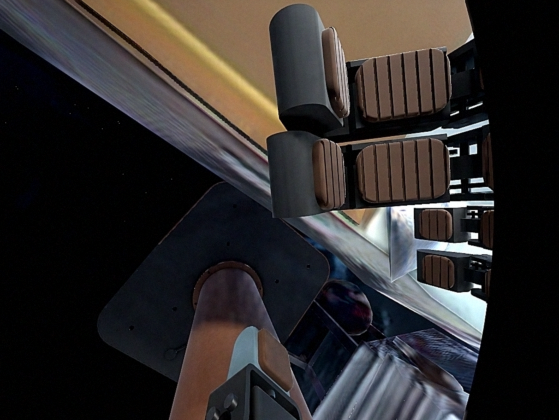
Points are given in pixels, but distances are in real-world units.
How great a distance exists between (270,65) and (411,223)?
0.471 ft

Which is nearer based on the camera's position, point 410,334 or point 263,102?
point 263,102

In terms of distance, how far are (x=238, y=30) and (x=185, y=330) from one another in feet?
2.192

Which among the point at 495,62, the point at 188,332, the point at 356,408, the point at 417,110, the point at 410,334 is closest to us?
the point at 495,62

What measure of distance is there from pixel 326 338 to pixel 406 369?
765 millimetres

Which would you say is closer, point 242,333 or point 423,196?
point 423,196

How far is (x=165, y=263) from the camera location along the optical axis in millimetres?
564

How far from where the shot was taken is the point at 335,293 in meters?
0.861

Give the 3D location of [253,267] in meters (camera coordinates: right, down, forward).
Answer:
(-0.076, 0.168, 0.625)

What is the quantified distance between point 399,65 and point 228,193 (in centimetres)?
57.1

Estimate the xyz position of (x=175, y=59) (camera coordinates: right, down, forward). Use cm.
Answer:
(-5.9, -8.6, 12.1)

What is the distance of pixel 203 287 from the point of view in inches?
21.36

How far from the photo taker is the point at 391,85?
0.061 metres

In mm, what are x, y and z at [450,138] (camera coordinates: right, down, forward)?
(55, -23, 68)

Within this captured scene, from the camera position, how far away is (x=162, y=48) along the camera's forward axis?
4.71 inches

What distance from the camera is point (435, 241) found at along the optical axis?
0.148 m

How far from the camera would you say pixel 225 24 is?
0.128 meters

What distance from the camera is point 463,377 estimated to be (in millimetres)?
283

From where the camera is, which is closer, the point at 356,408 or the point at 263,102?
the point at 263,102

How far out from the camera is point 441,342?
358 millimetres

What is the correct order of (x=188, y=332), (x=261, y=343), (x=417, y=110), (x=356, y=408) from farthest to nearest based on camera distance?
1. (x=188, y=332)
2. (x=356, y=408)
3. (x=261, y=343)
4. (x=417, y=110)

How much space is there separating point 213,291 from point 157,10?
1.475ft

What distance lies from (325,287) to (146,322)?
0.660 metres
